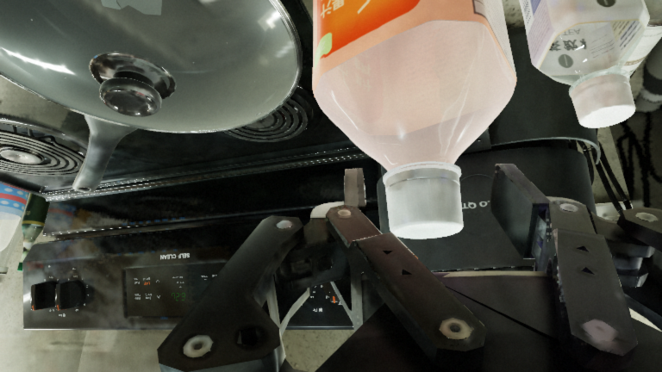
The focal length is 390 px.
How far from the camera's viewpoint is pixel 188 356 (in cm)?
7.4

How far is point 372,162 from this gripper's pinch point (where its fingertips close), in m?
0.49

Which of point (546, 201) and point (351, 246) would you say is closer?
point (351, 246)

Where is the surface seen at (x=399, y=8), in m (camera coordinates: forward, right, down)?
(0.155, 0.027, -0.071)

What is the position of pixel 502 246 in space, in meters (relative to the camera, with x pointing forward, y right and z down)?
(0.402, 0.178, 0.063)

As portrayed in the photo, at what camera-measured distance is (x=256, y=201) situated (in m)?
0.70

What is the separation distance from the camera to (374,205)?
0.65 metres

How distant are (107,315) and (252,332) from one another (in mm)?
798

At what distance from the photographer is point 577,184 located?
414mm

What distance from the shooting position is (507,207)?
14.7 cm

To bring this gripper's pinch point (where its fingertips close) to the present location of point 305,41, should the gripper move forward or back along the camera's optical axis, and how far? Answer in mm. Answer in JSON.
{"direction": "forward", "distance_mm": 230}

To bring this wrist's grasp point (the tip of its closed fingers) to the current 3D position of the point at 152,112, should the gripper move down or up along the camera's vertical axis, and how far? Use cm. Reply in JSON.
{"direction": "up", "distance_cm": 5.9}

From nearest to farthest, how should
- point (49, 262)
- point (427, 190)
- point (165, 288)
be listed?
point (427, 190), point (165, 288), point (49, 262)

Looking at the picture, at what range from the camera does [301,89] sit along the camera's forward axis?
0.50m

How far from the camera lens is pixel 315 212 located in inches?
5.28

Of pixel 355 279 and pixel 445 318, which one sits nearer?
pixel 445 318

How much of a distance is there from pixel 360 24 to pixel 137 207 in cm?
75.0

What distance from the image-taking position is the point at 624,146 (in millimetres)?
569

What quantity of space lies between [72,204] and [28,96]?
1.316ft

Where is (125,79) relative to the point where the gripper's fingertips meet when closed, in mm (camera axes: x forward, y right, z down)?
(119, -193, -78)

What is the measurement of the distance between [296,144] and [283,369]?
587 mm

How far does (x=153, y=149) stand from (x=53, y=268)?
35.7cm

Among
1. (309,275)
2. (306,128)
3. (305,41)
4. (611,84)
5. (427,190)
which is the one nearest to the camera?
(309,275)

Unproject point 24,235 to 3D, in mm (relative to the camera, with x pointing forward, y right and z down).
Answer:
(863, -679, 110)

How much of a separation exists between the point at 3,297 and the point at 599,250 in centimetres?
129.7

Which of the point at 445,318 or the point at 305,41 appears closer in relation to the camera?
the point at 445,318

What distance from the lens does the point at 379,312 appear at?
88mm
